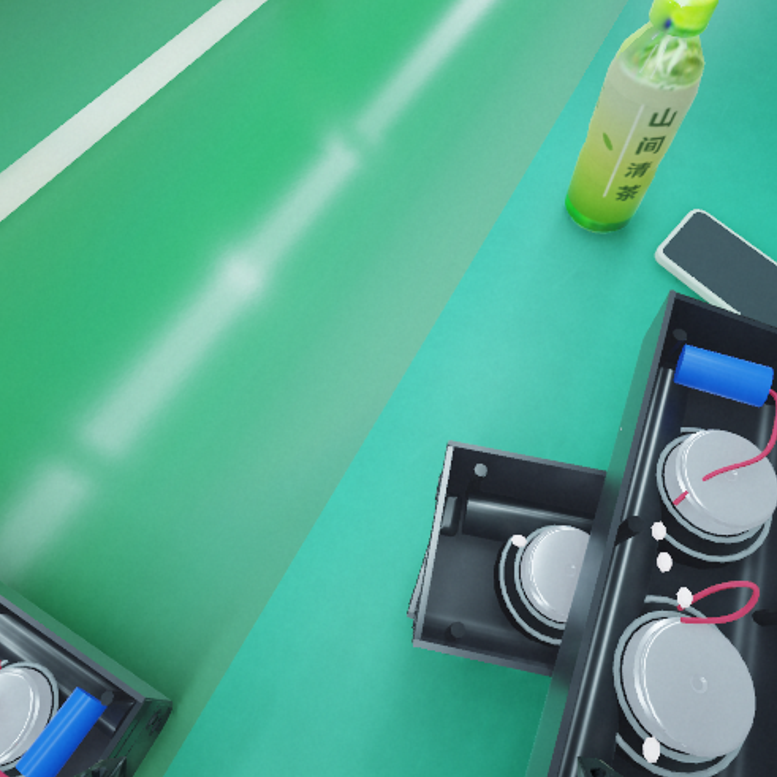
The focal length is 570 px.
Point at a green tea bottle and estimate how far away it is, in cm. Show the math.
Position in the image: (643, 132)
Endpoints: (603, 84), (680, 123)
Apparent size = sqrt((680 - 603)^2 + (123 - 84)^2) = 86 px
True size ≈ 6.2 cm
Depth = focal length * true size / apparent size = 570 * 6.2 / 86 = 41.1 cm
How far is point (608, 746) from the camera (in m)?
0.209
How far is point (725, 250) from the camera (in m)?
0.502
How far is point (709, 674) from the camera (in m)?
0.203
